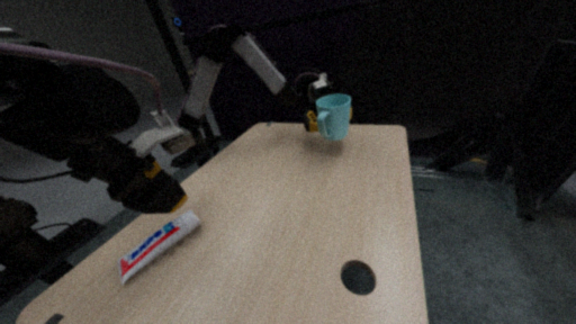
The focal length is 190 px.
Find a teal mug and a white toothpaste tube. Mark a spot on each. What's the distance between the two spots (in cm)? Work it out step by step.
Teal mug: pixel (331, 114), depth ≈ 47.8 cm
White toothpaste tube: pixel (178, 226), depth ≈ 38.6 cm
Offset in the image plane ≈ 41.1 cm
Depth offset = 47.8 - 38.6 = 9.2 cm
Straight-line distance = √(offset in the image plane² + depth offset²) = √(41.1² + 9.2²) = 42.1 cm
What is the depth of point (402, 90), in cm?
141.2
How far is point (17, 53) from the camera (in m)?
0.132
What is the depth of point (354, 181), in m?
0.465
